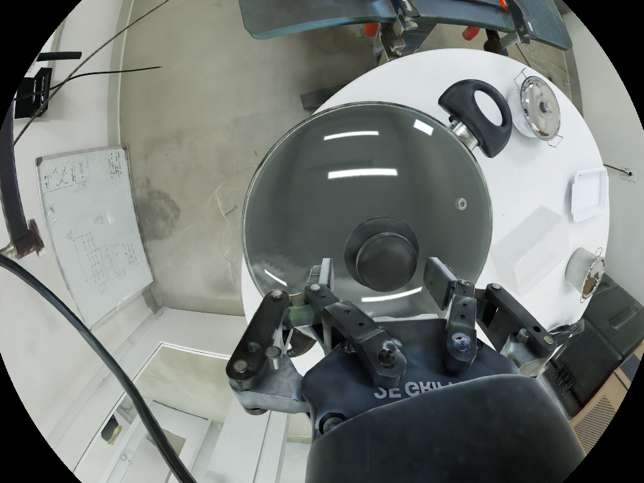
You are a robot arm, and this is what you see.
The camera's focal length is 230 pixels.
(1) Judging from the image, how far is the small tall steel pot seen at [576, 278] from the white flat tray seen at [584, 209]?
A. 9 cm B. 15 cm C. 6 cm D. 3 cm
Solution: B
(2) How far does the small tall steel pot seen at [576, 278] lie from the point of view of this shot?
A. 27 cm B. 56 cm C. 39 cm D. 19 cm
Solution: A
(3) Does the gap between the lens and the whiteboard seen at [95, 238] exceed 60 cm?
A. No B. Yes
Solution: B
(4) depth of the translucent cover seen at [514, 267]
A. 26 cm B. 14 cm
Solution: A
